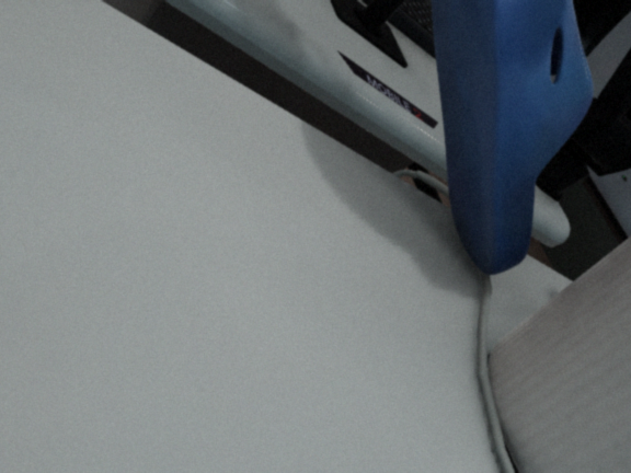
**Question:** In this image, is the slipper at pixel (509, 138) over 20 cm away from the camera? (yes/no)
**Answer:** yes

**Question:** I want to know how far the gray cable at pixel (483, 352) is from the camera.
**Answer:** 50.5 cm

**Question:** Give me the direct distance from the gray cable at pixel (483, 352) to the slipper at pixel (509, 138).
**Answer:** 14.1 cm

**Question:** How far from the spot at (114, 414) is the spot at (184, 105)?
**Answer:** 22.0 cm

